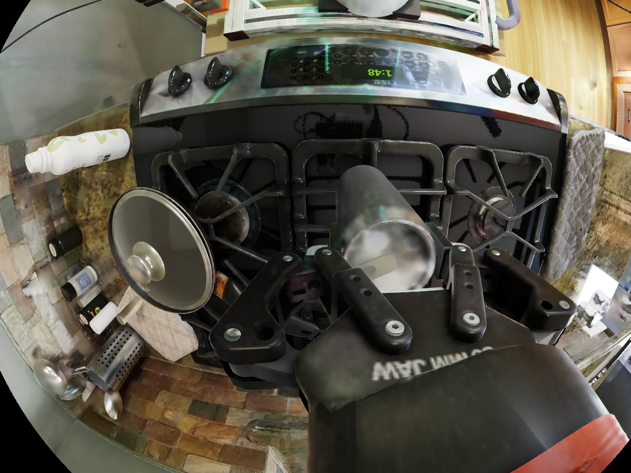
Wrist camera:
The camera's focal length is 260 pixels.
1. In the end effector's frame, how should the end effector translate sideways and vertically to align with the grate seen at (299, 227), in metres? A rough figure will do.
Shift 0.07 metres to the left and 0.06 metres down.
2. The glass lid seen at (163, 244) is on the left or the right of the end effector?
Hmm, left.
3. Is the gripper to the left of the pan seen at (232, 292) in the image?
Nope.
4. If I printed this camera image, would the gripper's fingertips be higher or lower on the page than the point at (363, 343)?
The gripper's fingertips are higher in the camera image.
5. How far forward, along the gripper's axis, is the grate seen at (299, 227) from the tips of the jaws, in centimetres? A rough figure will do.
Roughly 15 centimetres ahead of the tips.
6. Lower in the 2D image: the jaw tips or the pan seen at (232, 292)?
In the 2D image, the pan seen at (232, 292) appears lower than the jaw tips.
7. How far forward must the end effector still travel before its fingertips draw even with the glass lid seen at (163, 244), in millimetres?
89 millimetres in the pointing direction.
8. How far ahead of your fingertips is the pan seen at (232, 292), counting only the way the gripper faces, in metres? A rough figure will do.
I'd say 0.10 metres.
